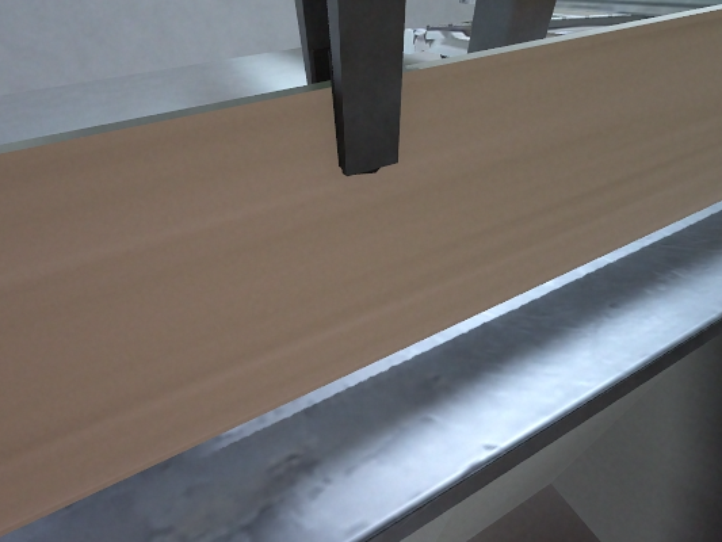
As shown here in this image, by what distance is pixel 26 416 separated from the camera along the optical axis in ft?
0.42

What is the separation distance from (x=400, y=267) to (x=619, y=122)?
15.7 centimetres

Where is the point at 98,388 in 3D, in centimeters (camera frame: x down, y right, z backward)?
(4.9, -11.0, -13.6)

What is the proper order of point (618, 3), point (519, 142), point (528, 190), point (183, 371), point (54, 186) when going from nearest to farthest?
1. point (54, 186)
2. point (183, 371)
3. point (519, 142)
4. point (528, 190)
5. point (618, 3)

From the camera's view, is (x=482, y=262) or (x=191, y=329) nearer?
(x=191, y=329)

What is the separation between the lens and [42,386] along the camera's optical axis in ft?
0.41

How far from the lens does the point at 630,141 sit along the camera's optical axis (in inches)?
9.04

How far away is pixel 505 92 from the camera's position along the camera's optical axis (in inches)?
6.37

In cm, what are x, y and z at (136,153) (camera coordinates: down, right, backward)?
(-3.7, -7.1, -10.3)

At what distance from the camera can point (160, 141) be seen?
10.4 centimetres

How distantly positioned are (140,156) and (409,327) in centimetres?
16.9

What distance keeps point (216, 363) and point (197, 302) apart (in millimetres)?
38

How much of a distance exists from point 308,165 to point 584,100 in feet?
0.51

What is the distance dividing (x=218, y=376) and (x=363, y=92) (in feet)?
0.46

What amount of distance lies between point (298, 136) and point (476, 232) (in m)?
0.12

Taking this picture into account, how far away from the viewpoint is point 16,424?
4.98 inches

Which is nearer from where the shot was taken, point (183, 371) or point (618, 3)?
point (183, 371)

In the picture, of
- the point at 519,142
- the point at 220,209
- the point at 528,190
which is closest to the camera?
the point at 220,209

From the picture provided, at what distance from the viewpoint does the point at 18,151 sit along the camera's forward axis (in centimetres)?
8.8

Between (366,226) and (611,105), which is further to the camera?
(611,105)

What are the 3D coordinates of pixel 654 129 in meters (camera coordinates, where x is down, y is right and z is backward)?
(-0.090, 0.186, -0.236)

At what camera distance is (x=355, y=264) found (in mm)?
171

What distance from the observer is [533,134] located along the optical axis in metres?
0.18
